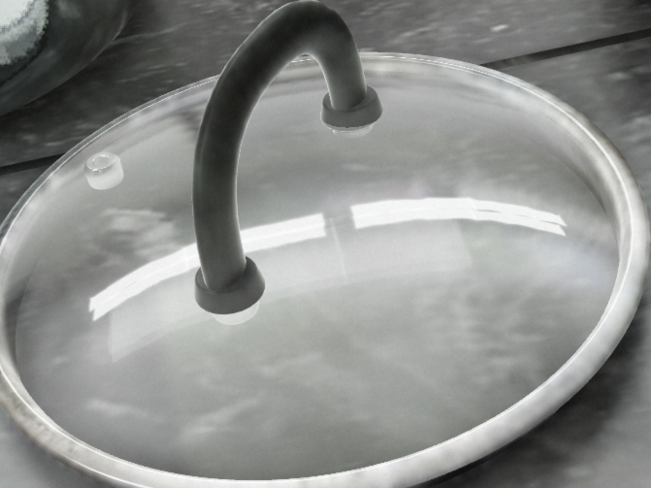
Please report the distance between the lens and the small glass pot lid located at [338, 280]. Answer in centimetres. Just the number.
29.7
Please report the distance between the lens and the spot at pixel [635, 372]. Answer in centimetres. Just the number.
29.8
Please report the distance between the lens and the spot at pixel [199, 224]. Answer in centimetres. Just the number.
28.4
